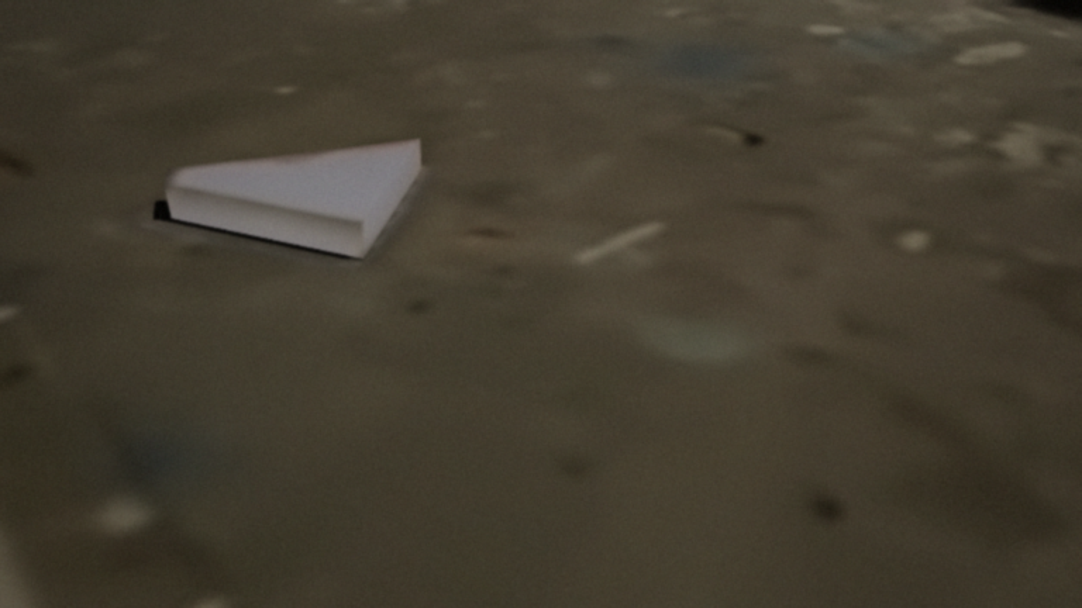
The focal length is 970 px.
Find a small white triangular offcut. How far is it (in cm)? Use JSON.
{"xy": [355, 196], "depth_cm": 28.7}
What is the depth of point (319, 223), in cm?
27.9
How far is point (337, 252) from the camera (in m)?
0.28
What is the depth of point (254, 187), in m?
0.29
